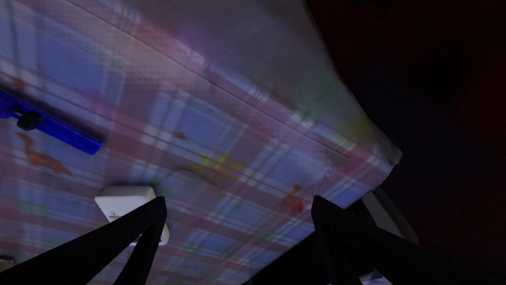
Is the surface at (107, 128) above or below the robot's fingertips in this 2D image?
above
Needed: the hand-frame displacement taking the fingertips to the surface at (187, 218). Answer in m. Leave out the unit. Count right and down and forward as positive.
(-0.082, 0.133, 0.122)
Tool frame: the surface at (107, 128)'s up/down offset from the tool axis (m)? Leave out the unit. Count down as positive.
-0.019
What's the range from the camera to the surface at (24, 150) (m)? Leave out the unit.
0.191
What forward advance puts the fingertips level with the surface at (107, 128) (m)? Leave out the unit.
0.086
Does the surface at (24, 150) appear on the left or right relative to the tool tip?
left
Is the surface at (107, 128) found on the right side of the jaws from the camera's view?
no
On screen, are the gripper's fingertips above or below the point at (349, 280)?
above
